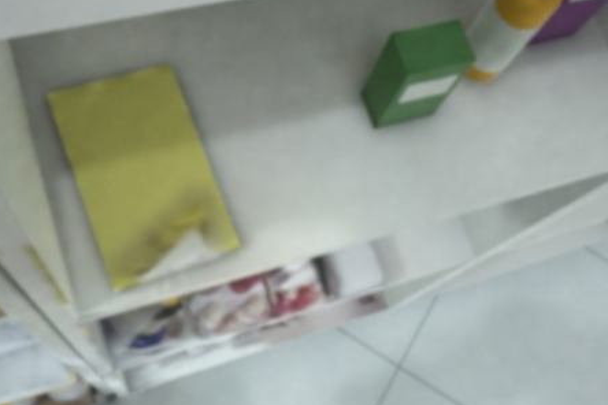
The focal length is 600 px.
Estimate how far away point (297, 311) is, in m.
0.847
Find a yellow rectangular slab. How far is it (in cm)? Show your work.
Position in the image: (151, 134)
Endpoints: (111, 78), (178, 270)
Apparent size = sqrt((178 - 111)^2 + (270 - 78)^2) = 203 px
True size ≈ 18.2 cm
Depth = focal length * true size / apparent size = 600 * 18.2 / 203 = 53.8 cm
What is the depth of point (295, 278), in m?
0.816
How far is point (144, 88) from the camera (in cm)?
53.0
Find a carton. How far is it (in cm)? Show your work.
Position in the image: (396, 92)
Endpoints: (364, 85), (476, 58)
Apparent size = sqrt((476 - 364)^2 + (85 - 58)^2) = 115 px
True size ≈ 10.5 cm
Depth = focal length * true size / apparent size = 600 * 10.5 / 115 = 54.8 cm
